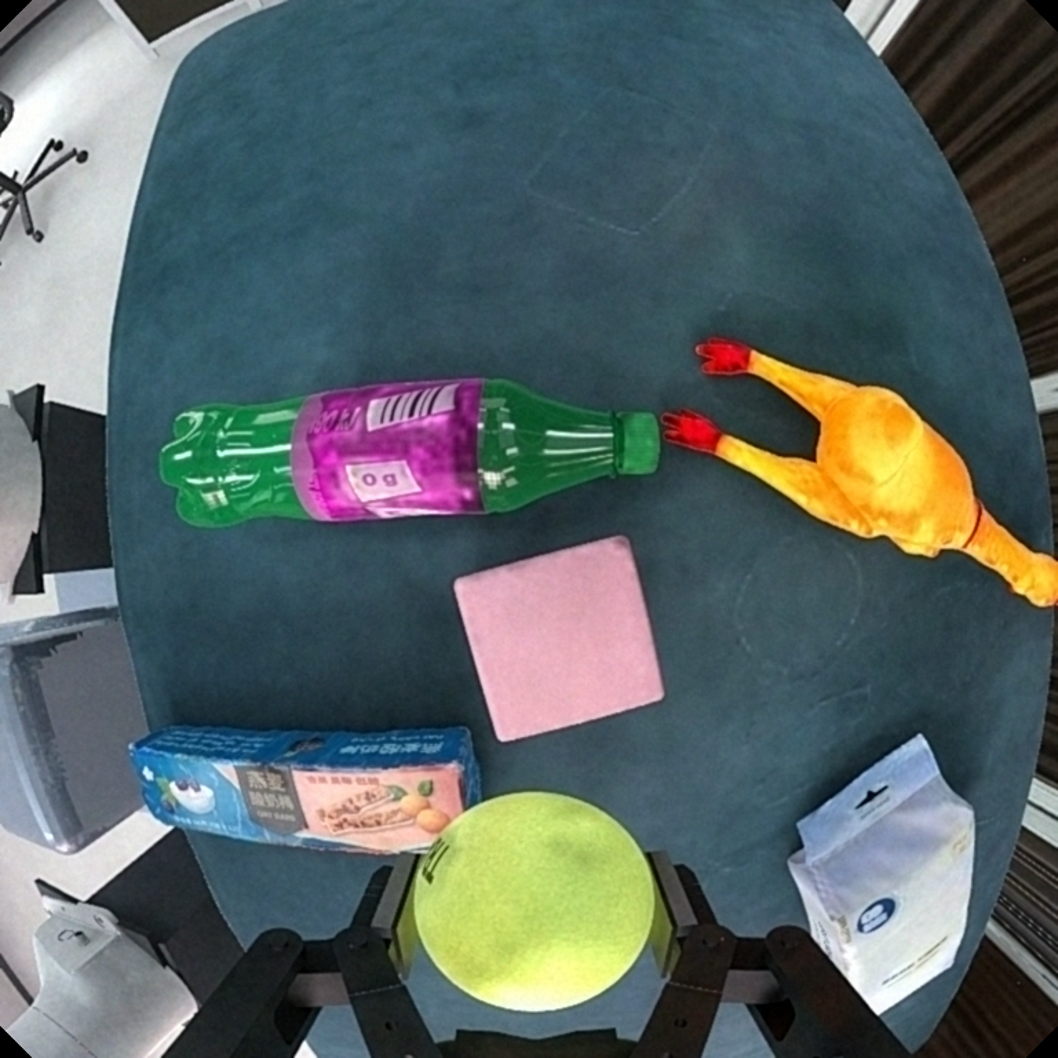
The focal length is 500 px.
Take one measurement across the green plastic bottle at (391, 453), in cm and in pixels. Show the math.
Actual size: about 5.8 cm
Endpoints: (388, 384), (395, 516)
Size in pixels = sqrt((395 - 388)^2 + (516 - 384)^2) = 132 px
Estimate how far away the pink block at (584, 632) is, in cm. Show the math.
Actual size: about 6.8 cm
Endpoints: (475, 662), (647, 615)
Size in pixels = sqrt((647 - 475)^2 + (662 - 615)^2) = 178 px
Distance from the camera = focal length * actual size / size in pixels = 500 * 6.8 / 178 = 19.1 cm
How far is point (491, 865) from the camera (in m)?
0.098
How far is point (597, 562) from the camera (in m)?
0.187
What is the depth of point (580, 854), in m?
0.100
